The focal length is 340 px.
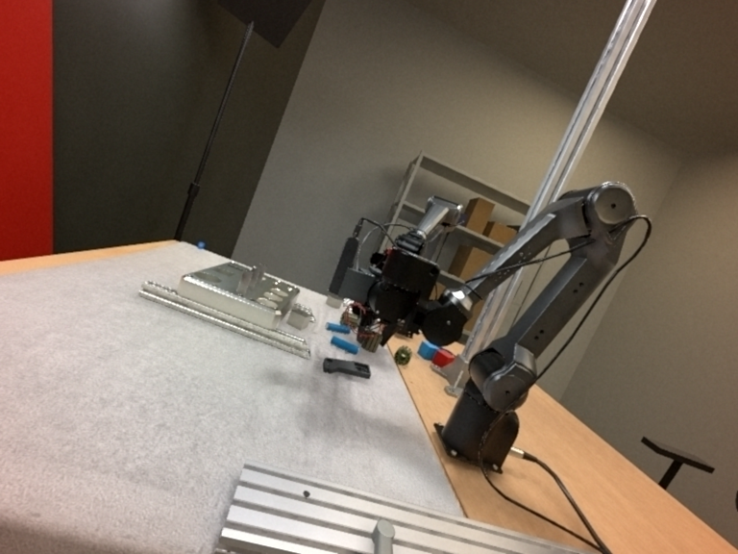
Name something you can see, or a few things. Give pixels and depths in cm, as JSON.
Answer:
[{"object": "dark grey bracket plate", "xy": [331, 364], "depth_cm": 61.8}, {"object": "silver metal fixture board", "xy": [254, 309], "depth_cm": 61.2}]

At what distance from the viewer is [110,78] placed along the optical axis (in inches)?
40.83

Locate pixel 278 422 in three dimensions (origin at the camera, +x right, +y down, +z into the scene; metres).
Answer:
(-0.112, 0.180, 0.420)

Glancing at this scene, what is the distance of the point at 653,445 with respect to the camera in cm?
126.6

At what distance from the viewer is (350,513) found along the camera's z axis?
0.315m

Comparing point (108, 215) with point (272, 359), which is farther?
point (108, 215)

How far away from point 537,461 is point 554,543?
17.7 centimetres

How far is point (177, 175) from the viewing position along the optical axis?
1657 millimetres

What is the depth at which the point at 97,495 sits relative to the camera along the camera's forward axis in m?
0.253

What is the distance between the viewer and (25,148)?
0.859m

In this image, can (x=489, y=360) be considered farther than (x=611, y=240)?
Yes

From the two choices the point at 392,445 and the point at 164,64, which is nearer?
the point at 392,445

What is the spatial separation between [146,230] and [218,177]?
73.7 cm

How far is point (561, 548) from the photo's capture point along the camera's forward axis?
14.99 inches

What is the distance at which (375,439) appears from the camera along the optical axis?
1.545 ft

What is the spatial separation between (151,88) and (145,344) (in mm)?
1194

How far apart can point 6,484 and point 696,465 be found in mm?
1887

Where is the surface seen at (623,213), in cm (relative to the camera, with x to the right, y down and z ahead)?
(33.1, -8.3, 44.2)
